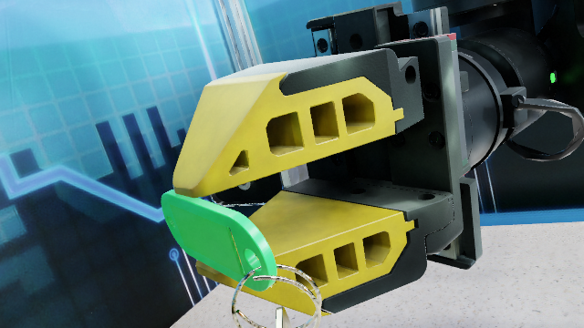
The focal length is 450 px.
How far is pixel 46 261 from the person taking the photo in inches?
20.05

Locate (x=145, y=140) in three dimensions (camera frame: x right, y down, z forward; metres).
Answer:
(-0.207, -0.033, 0.642)

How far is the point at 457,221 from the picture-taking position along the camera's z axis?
0.513 feet

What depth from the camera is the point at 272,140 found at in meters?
0.134

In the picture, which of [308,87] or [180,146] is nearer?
[308,87]

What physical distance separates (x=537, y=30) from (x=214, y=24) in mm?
635

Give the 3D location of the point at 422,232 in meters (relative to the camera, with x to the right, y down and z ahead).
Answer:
(0.042, 0.022, 0.147)

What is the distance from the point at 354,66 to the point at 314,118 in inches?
0.74

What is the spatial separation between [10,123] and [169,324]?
1.088ft

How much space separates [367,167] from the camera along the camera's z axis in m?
0.181

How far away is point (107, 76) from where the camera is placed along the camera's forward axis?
605mm

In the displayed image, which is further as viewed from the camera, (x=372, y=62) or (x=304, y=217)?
(x=304, y=217)

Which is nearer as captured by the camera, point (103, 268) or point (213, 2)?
point (103, 268)

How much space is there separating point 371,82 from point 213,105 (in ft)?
0.150

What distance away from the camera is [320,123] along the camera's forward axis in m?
0.132

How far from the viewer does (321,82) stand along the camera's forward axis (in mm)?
123

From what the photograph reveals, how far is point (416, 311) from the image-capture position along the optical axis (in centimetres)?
50.4

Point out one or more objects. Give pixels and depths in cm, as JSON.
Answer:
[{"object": "metal split ring", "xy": [319, 302], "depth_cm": 10.8}, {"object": "green key tag", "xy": [202, 222], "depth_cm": 11.6}]
